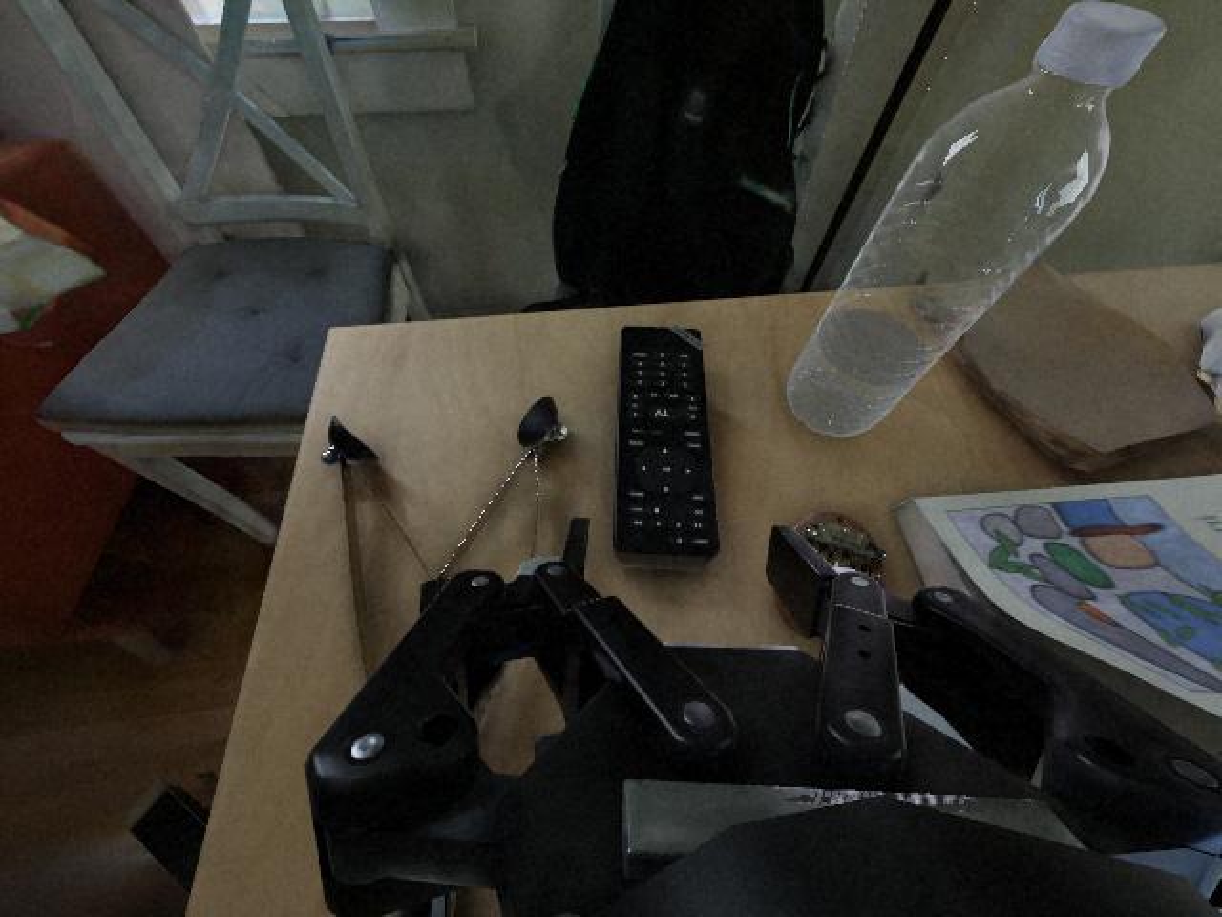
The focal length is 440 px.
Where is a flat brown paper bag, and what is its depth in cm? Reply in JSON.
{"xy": [1106, 373], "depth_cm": 29.0}
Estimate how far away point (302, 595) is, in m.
0.236
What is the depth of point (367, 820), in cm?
6.1
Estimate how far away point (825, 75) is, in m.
0.637
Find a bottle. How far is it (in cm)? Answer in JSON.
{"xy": [1030, 193], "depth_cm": 15.4}
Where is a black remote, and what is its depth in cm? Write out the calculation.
Pixel: (674, 426)
Edge pixels: (614, 447), (712, 447)
Apparent size = 712 − 614 = 98 px
Physical size ≈ 5.6 cm
Depth = focal length × physical size / apparent size = 440 × 5.6 / 98 = 25.1 cm
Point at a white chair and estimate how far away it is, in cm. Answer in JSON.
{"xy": [247, 394], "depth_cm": 61.8}
